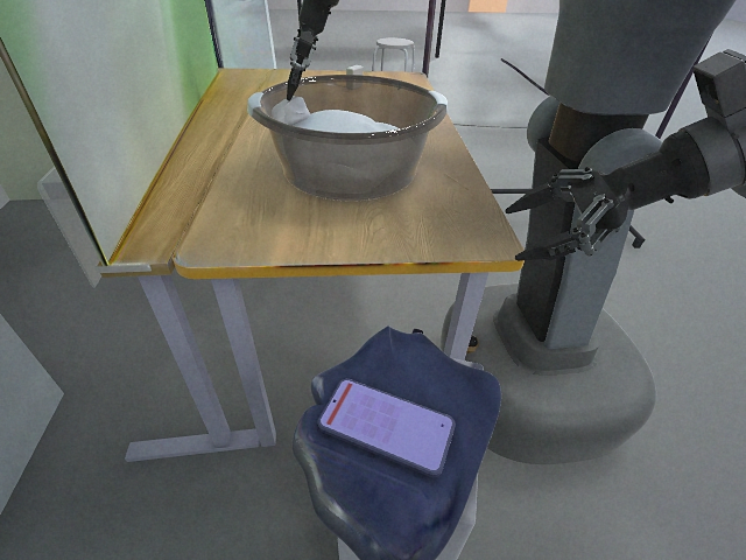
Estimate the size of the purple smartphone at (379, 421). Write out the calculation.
True span ~ 16.0 cm
Edge pixels: (328, 400), (448, 450)
Apparent span = sqrt((448 - 328)**2 + (450 - 400)**2) = 130 px
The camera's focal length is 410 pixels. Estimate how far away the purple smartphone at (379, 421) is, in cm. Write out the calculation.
Depth = focal length * true span / apparent span = 410 * 16.0 / 130 = 50.5 cm
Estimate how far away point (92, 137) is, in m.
0.62
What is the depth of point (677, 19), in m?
0.57
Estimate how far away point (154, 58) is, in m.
0.91
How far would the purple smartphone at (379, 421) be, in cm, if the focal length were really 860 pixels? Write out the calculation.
Depth = focal length * true span / apparent span = 860 * 16.0 / 130 = 105.8 cm
